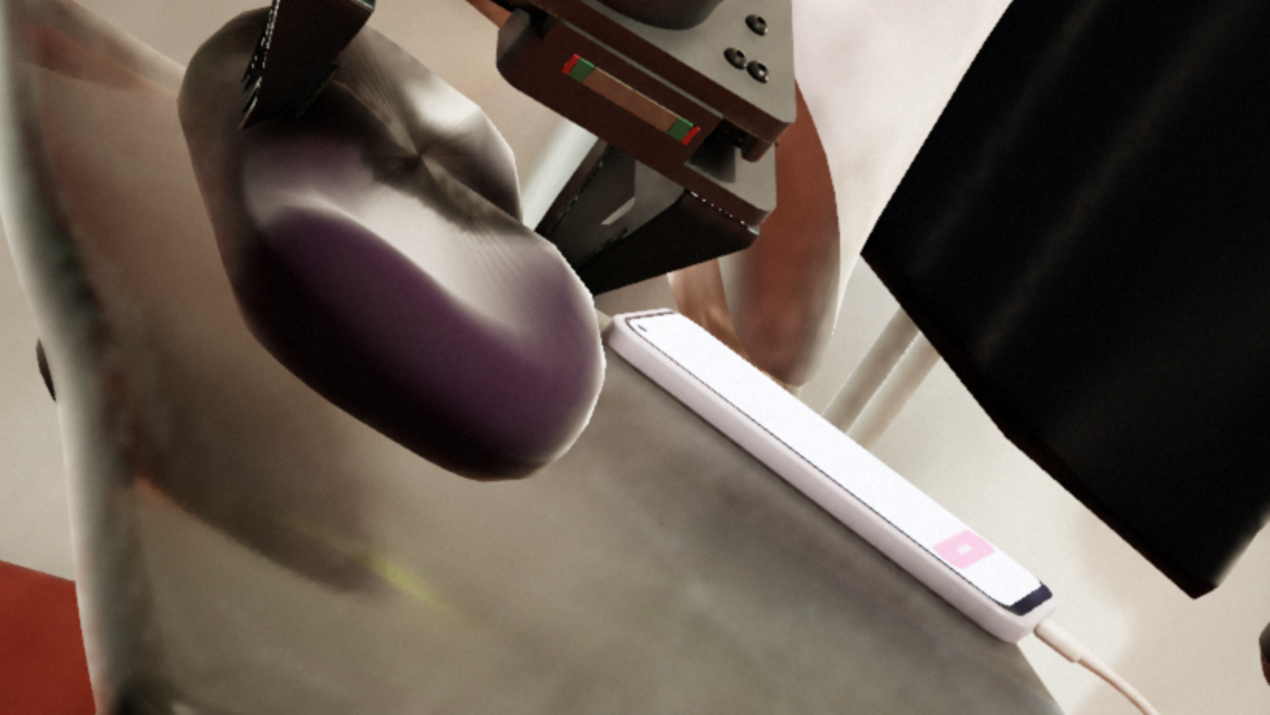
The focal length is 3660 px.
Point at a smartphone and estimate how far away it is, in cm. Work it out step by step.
Location: (778, 451)
Edges: (621, 314), (1036, 625)
Apparent size = sqrt((1036 - 621)**2 + (625 - 314)**2) = 519 px
Real size ~ 16.2 cm
Distance = focal length * real size / apparent size = 3660 * 16.2 / 519 = 114.2 cm
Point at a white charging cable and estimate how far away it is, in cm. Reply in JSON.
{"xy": [1083, 658], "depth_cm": 114.6}
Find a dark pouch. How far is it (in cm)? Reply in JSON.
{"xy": [382, 217], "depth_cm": 78.0}
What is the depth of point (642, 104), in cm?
78.7
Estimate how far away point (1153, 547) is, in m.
1.52
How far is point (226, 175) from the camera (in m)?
0.81
